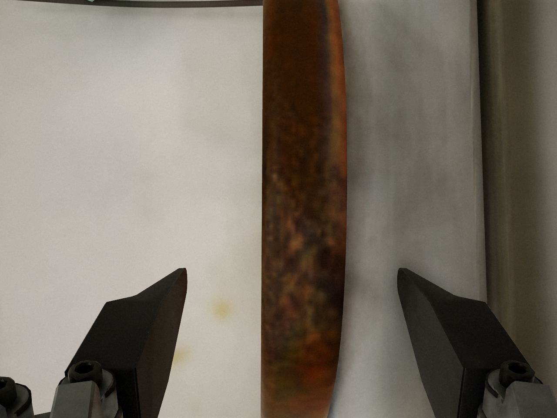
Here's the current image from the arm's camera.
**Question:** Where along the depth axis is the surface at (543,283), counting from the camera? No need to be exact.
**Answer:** It's about 18 cm away.

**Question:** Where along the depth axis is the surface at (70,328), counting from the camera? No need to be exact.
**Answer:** It's about 75 cm away.

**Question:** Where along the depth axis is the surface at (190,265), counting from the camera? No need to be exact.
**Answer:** It's about 76 cm away.

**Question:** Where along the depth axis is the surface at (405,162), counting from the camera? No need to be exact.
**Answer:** It's about 19 cm away.

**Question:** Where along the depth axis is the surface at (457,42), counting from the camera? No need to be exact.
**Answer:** It's about 19 cm away.

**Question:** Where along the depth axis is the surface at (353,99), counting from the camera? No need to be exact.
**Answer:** It's about 19 cm away.

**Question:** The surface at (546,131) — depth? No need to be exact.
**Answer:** 19 cm or so.

